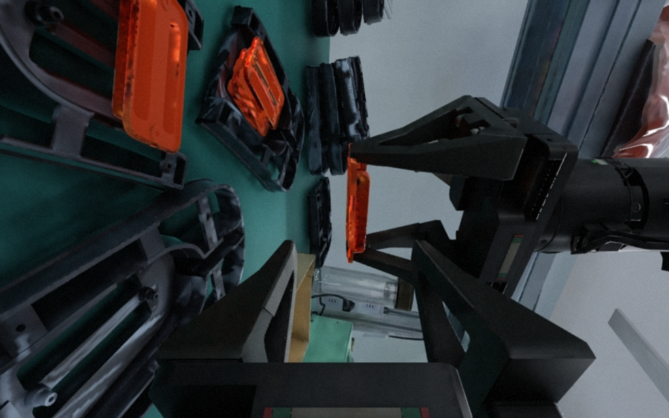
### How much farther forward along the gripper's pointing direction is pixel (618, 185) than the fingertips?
approx. 30 mm

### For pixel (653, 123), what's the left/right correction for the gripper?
right 267 mm

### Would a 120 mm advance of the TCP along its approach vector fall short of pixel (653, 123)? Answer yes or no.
yes

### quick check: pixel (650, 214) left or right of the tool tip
right

